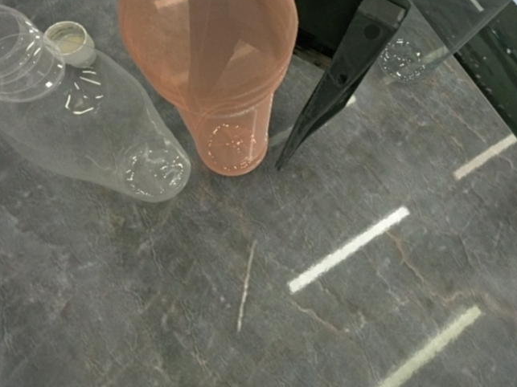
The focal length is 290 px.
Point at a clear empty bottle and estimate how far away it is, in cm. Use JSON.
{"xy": [104, 129], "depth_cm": 11.7}
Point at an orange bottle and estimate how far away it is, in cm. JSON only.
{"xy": [243, 20], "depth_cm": 8.7}
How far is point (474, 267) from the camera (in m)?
0.258
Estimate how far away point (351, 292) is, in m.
0.240
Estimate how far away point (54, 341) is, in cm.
20.9
